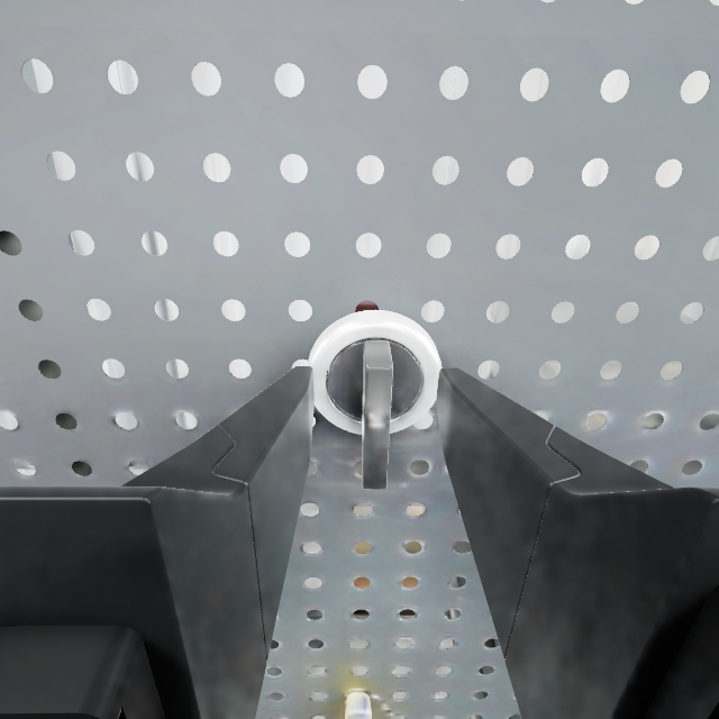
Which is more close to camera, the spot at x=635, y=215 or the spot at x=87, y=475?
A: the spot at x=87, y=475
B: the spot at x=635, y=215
B
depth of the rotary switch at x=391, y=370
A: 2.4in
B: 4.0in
B
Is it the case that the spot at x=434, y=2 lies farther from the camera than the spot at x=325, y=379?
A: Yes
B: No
B
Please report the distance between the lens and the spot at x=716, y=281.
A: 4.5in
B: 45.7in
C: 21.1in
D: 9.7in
A
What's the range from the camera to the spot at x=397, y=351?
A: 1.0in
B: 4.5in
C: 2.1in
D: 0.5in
B
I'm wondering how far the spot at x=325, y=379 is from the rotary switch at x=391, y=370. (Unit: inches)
0.9in
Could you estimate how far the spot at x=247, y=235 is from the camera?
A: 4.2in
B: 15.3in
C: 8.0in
A
